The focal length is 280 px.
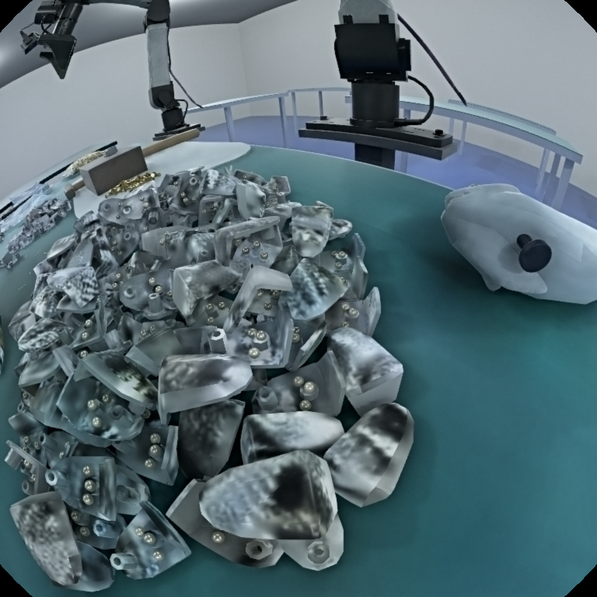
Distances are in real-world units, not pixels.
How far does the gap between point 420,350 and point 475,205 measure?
5.6 cm

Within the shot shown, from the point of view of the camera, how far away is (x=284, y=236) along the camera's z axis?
141mm

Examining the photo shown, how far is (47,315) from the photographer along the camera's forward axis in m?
0.088

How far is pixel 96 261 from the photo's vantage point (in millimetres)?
134

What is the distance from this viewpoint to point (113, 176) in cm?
27.4

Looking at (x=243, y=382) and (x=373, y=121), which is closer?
(x=243, y=382)

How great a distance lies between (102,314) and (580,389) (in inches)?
7.36

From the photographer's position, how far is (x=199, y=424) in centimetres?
6.5

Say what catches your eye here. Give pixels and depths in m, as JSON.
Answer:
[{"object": "gray cap", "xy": [256, 205], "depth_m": 0.136}]

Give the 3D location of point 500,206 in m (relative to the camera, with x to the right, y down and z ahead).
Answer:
(0.072, -0.033, 0.076)

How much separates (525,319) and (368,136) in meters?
0.286

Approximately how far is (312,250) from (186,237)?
0.058m

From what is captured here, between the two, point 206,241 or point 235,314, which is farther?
point 206,241

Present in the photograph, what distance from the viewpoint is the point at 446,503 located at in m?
0.051

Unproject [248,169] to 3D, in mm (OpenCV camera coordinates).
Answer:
(-48, -124, 243)

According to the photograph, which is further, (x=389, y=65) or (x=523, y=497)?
(x=389, y=65)

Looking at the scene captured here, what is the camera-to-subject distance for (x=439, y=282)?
11.1cm

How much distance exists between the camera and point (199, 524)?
51 mm
